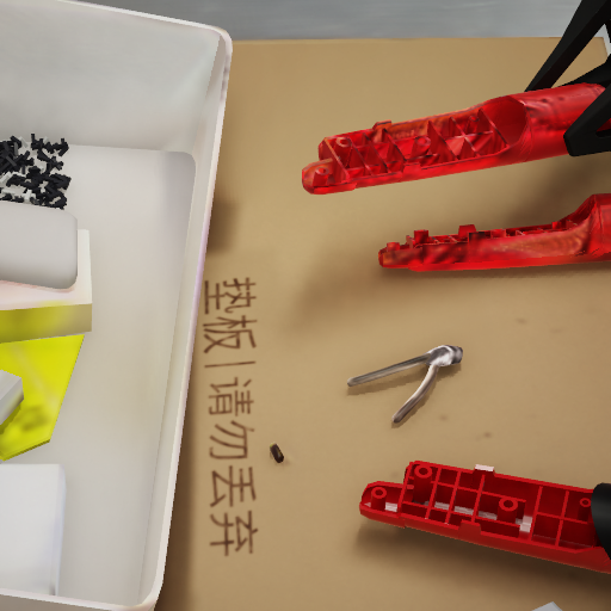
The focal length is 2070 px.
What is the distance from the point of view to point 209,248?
1.074 metres

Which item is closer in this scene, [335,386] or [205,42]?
[335,386]

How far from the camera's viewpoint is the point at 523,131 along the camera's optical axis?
1.009 metres

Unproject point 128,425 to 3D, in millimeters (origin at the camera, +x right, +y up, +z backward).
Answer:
(-84, -57, -982)

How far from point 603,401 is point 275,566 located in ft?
0.622

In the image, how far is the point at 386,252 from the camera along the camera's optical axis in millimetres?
1048

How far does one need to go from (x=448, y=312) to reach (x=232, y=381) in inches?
4.69

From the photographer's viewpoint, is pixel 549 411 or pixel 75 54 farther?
pixel 75 54

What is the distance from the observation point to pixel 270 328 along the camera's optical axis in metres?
1.035

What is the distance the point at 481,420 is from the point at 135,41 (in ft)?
0.895

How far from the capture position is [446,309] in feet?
3.440

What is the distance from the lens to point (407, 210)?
1100 millimetres

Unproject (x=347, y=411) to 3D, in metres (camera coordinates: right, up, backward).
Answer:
(0.020, -0.051, -0.997)

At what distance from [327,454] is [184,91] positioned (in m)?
0.232

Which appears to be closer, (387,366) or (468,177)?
(387,366)

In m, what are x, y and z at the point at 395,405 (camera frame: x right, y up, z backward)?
(0.044, -0.048, -1.001)

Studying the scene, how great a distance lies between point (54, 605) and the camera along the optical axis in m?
0.814

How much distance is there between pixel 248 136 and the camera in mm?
1138

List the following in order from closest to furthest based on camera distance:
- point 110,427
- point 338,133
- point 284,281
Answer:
point 110,427, point 284,281, point 338,133

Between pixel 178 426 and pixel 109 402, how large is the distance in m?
0.114

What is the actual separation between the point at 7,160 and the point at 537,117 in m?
0.286

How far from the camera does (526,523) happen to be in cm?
93.3

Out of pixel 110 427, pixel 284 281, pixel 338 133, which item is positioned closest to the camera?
pixel 110 427
